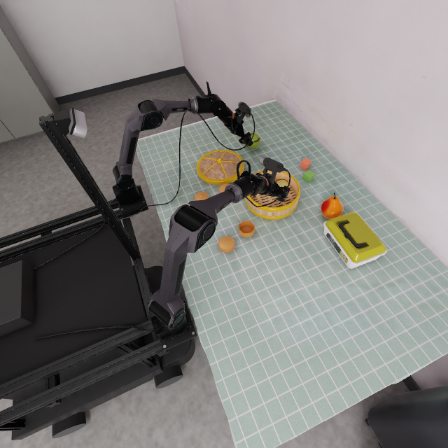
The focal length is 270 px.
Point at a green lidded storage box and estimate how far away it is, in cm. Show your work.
Pixel: (348, 236)
Endpoints: (338, 216), (370, 261)
Size in pixels = sqrt((370 - 338)**2 + (261 - 216)**2) = 55 px
True size ~ 18.0 cm
Distance from the camera = focal length * true size / size in pixels = 270 * 18.0 / 55 = 88.4 cm
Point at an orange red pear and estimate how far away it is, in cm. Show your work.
Pixel: (334, 207)
Endpoints: (322, 213), (340, 201)
Size in pixels = sqrt((340 - 322)**2 + (213 - 201)**2) = 22 px
True size ~ 7.9 cm
Distance from the camera = focal length * true size / size in pixels = 270 * 7.9 / 22 = 97.0 cm
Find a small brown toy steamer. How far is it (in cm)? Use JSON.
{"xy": [243, 227], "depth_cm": 105.0}
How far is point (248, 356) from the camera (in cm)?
78.6
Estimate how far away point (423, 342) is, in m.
0.780
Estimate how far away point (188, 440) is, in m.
1.272
